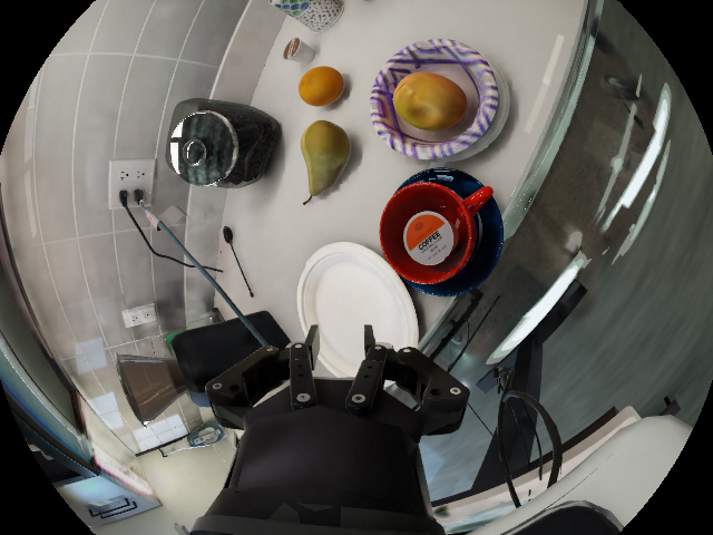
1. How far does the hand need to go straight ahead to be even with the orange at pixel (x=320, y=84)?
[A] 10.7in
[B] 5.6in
[B] 5.6in
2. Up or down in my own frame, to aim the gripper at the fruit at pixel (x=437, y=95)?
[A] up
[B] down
[A] up
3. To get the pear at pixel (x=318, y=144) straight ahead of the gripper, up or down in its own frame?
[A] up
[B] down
[A] up
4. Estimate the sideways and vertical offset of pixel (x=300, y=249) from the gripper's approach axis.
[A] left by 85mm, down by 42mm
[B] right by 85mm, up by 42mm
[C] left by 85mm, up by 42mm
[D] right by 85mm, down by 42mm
[C] left by 85mm, up by 42mm
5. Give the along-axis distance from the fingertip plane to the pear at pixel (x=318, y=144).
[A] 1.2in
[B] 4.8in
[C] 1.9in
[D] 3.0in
[B] 4.8in
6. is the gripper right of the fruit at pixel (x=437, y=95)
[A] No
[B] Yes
[A] No
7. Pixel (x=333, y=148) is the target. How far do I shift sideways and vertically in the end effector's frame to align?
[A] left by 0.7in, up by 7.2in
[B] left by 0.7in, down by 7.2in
[A] left by 0.7in, up by 7.2in
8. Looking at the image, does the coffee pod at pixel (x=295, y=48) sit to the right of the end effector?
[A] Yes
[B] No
[B] No
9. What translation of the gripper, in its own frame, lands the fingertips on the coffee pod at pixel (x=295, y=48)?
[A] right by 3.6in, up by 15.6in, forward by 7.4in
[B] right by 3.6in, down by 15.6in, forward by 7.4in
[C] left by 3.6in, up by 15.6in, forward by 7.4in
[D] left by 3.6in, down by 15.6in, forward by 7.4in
[C] left by 3.6in, up by 15.6in, forward by 7.4in
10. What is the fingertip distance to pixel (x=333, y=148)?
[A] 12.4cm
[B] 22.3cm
[B] 22.3cm
